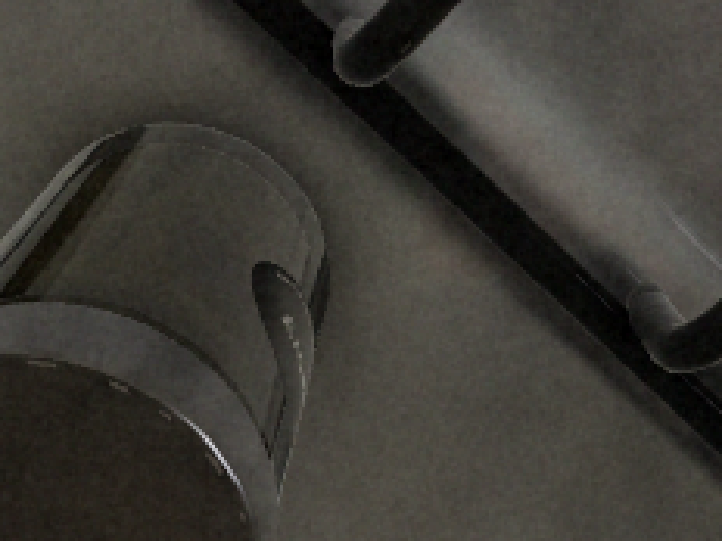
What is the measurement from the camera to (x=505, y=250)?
246 millimetres

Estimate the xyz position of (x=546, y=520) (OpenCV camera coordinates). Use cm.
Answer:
(2.9, 3.9, 26.1)

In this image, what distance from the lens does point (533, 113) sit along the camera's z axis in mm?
259

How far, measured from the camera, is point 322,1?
247 millimetres

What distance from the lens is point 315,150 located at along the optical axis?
24.4 centimetres

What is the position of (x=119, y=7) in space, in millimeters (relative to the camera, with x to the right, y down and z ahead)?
(-33, -36, 239)

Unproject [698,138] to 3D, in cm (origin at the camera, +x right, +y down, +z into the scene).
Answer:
(5.3, -2.1, 26.5)

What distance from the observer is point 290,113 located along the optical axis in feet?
0.796

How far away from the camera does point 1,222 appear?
0.251 meters

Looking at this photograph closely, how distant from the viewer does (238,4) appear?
23.8 cm

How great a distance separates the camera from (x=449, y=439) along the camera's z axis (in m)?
0.257

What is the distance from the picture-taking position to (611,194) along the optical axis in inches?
10.31
